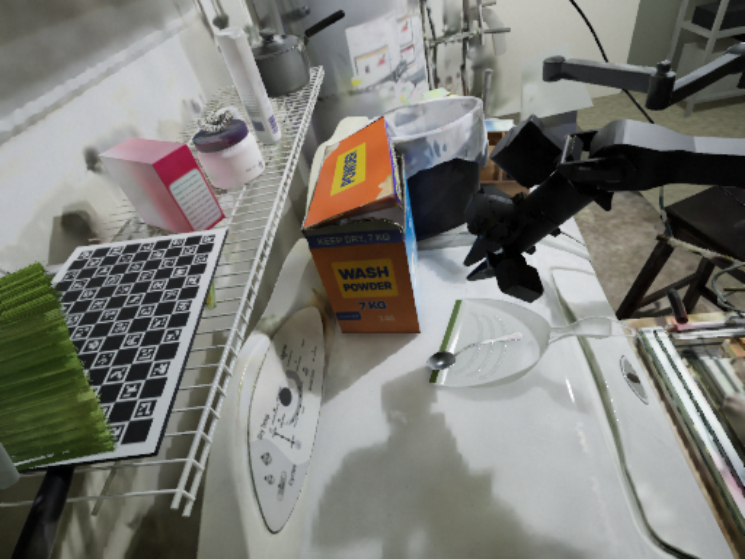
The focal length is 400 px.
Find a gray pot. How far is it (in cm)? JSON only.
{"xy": [285, 76], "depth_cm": 103.0}
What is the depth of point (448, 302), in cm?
83.1
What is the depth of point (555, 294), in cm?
80.3
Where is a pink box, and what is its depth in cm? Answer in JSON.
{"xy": [175, 181], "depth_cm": 56.6}
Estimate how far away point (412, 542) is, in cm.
53.6
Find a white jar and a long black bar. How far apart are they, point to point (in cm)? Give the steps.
White jar: at (240, 169), depth ≈ 70.5 cm
Long black bar: at (32, 534), depth ≈ 27.1 cm
Difference in the image plane ≈ 36.5 cm
Depth difference = 70.5 − 27.1 = 43.4 cm
Distance = √(difference in the image plane² + depth difference²) = √(36.5² + 43.4²) = 56.7 cm
